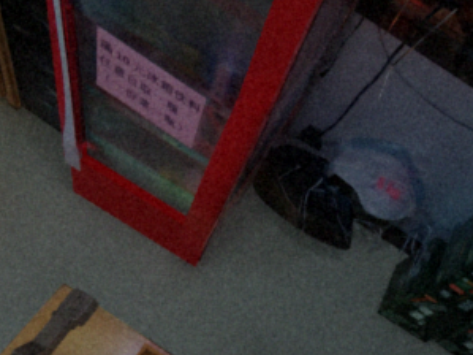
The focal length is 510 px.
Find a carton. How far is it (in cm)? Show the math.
Location: (404, 297)
Endpoints: (406, 258), (433, 339)
Apparent size = √((433 - 406)² + (339 - 258)²) = 85 px
Actual size ≈ 33.7 cm
Depth = focal length × actual size / apparent size = 510 × 33.7 / 85 = 202.2 cm
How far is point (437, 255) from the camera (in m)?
1.909
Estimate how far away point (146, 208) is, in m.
1.685
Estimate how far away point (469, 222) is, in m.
1.851
